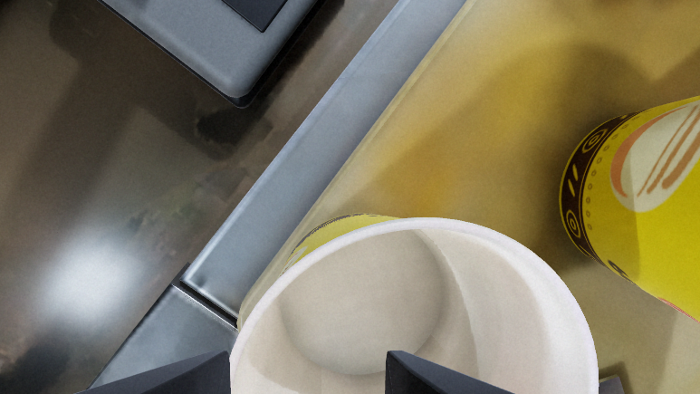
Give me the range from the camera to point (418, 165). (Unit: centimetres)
21.9cm.
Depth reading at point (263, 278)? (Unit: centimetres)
21.6cm.
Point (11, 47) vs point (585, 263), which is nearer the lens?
Point (585, 263).
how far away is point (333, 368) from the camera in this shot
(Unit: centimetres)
21.8cm.
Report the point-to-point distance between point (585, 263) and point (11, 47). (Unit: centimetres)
118.3cm.
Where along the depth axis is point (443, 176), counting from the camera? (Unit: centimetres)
22.1cm.
